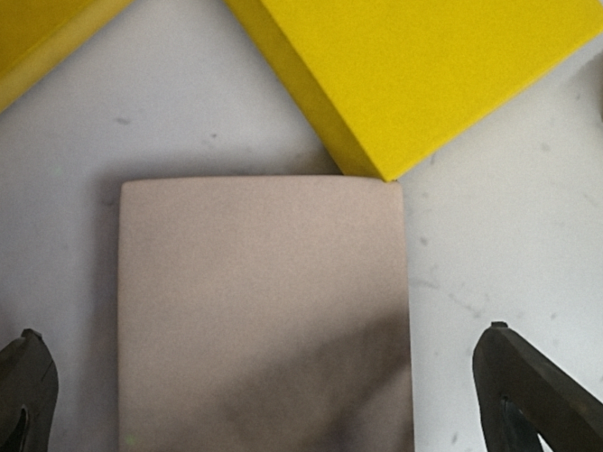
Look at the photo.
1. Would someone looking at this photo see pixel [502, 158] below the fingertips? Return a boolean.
False
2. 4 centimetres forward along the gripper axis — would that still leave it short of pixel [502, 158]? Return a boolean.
True
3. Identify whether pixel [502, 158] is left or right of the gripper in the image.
Right
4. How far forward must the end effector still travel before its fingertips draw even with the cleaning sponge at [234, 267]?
2.0 centimetres
